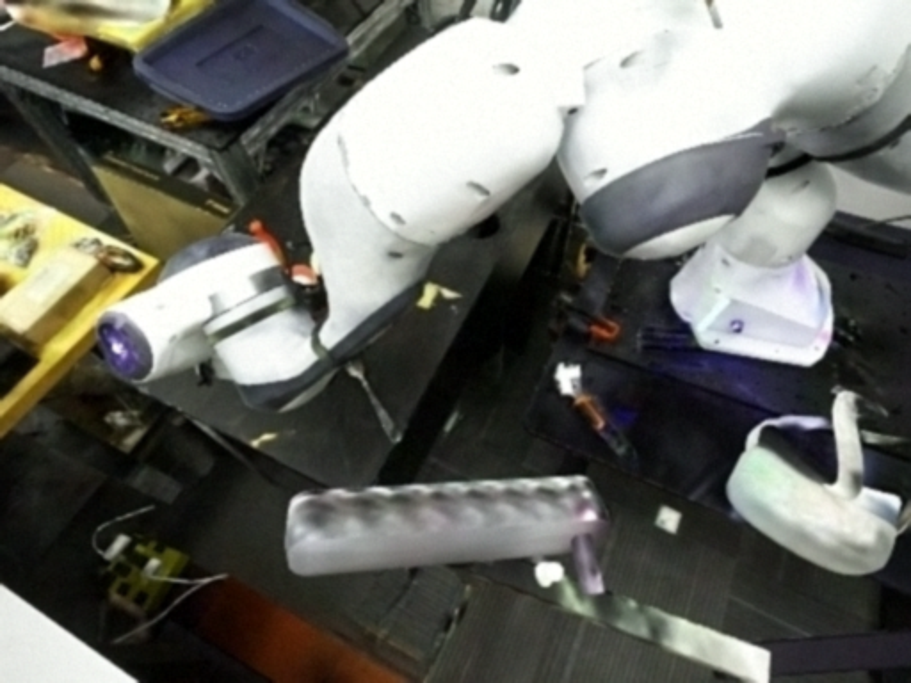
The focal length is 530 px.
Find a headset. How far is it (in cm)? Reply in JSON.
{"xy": [863, 538], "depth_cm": 58.5}
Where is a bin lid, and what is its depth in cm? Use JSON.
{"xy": [248, 61], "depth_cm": 105.9}
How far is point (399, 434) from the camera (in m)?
0.78
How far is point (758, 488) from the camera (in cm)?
62.1
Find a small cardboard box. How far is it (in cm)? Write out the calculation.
Pixel: (38, 296)
Opposite edges: (33, 273), (73, 316)
Size in the image = √((73 - 33)² + (316 - 273)²) = 59 px
Real size ≈ 9.4 cm
Distance = focal length · real size / size in the image = 530 · 9.4 / 59 = 84.4 cm
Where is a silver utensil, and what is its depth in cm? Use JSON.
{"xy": [358, 369], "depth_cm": 83.1}
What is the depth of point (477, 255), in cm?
93.7
